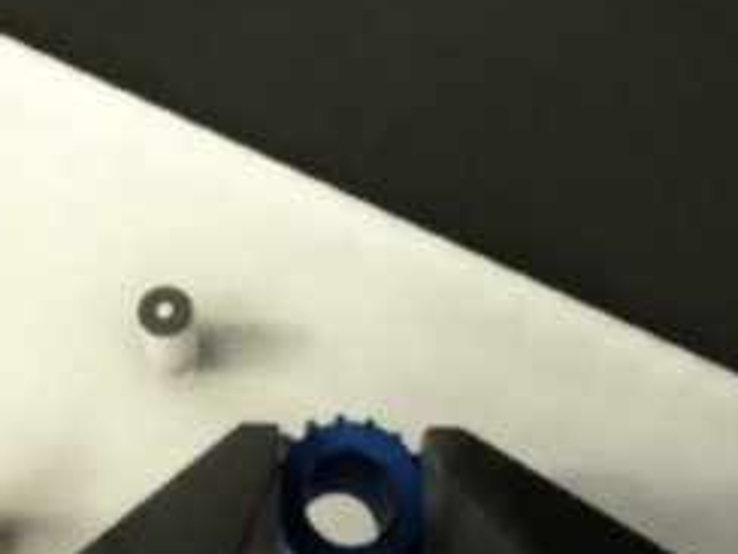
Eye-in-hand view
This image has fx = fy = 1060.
At what distance from the camera does the surface at (630, 376) appear? Use cm.
From the viewpoint of this photo, the surface at (630, 376) is 17.3 centimeters away.
Find the distance between the surface at (688, 171) and the camera. Use cm.
The distance from the camera to the surface at (688, 171) comes out to 19.7 centimeters.
What's the distance from my viewpoint to the surface at (464, 525)? Use cm.
Measured from the camera, the surface at (464, 525) is 9.1 centimeters away.
Quick one: depth of the surface at (385, 264)? Use cm.
In camera coordinates, the surface at (385, 264) has a depth of 17.7 centimeters.
